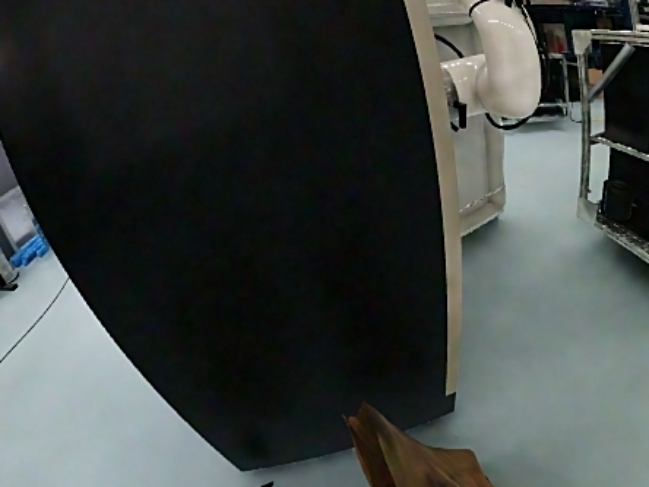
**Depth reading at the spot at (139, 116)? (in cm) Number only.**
21.4

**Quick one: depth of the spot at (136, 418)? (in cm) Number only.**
63.2

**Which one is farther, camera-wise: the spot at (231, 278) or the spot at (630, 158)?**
spot at (630, 158)

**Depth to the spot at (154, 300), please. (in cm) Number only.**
29.0

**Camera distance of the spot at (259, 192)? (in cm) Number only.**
26.2

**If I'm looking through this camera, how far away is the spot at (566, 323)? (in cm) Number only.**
57.2

